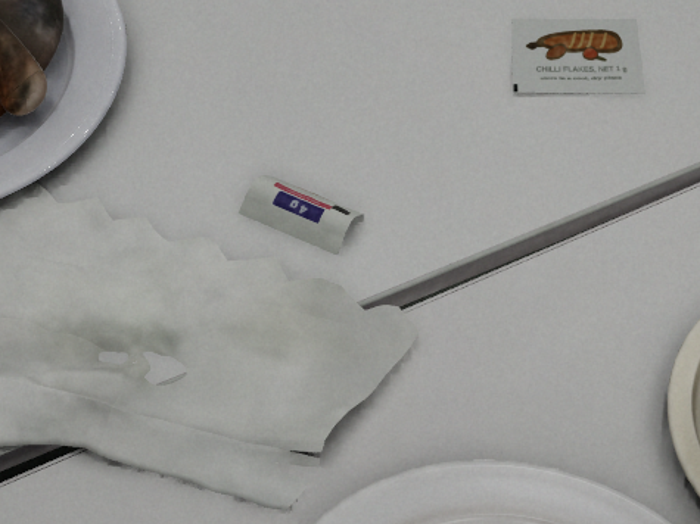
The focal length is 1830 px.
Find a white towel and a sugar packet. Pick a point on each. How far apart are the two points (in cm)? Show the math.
White towel: pixel (302, 371), depth ≈ 76.3 cm
Sugar packet: pixel (294, 211), depth ≈ 80.6 cm
Difference in the image plane ≈ 6.8 cm
Depth difference = 80.6 - 76.3 = 4.3 cm
Total distance = √(difference in the image plane² + depth difference²) = √(6.8² + 4.3²) = 8.0 cm
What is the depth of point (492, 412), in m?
0.754
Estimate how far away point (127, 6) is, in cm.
89.1
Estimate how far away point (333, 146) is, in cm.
83.8
